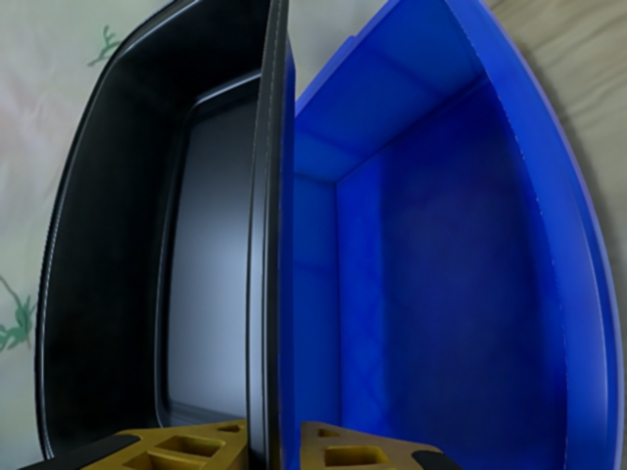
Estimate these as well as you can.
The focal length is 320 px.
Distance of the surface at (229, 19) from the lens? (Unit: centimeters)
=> 13.3 centimeters or so.
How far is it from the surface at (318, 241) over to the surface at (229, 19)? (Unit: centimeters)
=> Straight line: 21.3 centimeters.
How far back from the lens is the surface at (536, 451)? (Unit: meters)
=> Close to 0.110 meters.
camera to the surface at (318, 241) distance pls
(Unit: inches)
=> Estimated at 12.1 inches.
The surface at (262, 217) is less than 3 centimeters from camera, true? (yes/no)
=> no
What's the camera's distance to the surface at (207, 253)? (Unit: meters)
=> Maybe 0.138 meters.
